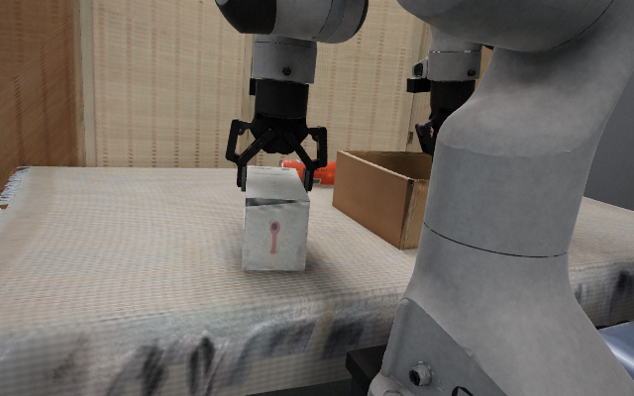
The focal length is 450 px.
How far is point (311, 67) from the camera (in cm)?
61.4
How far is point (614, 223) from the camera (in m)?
1.022
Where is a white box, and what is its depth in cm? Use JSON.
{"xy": [274, 239], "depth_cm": 59.2}
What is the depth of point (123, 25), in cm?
107.2
